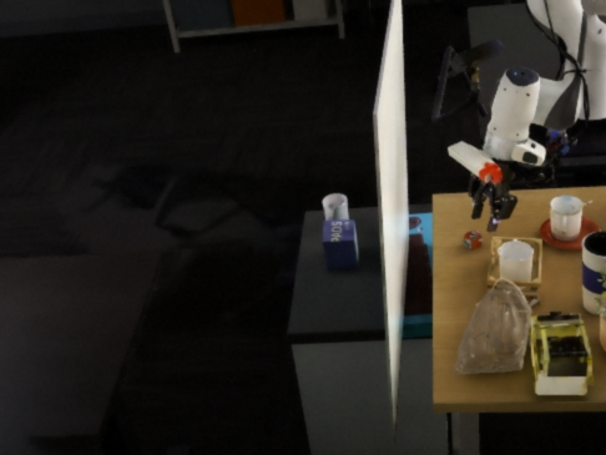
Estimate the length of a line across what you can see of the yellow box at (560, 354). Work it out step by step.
Physical size: about 11.4 cm
Edges: (531, 356), (590, 352)
Apparent size = sqrt((590 - 531)^2 + (356 - 352)^2) = 59 px
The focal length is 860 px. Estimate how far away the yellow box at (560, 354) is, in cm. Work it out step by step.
Distance from the camera = focal length * physical size / apparent size = 860 * 11.4 / 59 = 166.2 cm
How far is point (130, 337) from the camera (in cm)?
195.9
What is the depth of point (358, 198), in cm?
365.1
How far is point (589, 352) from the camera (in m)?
1.549
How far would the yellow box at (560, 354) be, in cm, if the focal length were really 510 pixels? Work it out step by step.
Distance from the camera = focal length * physical size / apparent size = 510 * 11.4 / 59 = 98.5 cm
